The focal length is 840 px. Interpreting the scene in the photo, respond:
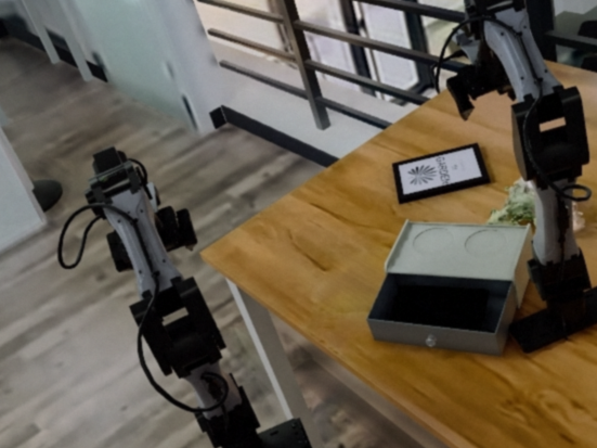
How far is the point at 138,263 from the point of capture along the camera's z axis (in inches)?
43.86

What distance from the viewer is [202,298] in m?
1.082

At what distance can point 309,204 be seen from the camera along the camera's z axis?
1970 mm

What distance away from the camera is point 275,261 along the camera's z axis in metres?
1.829

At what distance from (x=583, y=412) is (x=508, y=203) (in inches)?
20.65

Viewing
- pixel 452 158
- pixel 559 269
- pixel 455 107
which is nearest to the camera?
pixel 559 269

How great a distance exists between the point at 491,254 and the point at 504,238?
0.161 ft

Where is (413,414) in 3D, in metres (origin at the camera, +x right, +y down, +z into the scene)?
(0.190, 0.316, 1.394)

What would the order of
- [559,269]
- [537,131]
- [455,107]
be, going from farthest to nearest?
[455,107] > [559,269] > [537,131]

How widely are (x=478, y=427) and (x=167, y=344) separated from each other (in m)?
0.539

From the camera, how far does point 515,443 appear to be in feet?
4.228

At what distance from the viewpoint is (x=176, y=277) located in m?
1.091

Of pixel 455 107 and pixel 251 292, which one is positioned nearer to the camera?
pixel 251 292

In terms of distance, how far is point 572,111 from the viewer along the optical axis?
1154 millimetres

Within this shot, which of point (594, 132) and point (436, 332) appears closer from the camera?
point (436, 332)

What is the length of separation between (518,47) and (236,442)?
74.4 centimetres

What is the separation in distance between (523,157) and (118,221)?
1.868ft

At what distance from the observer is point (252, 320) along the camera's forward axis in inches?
78.79

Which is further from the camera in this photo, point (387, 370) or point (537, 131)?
point (387, 370)

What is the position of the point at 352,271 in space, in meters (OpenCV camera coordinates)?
(0.111, 0.098, 1.728)

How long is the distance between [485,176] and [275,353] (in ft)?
2.205

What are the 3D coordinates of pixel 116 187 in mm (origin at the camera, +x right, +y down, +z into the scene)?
(-258, -52, 1195)

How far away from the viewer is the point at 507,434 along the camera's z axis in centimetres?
130.5
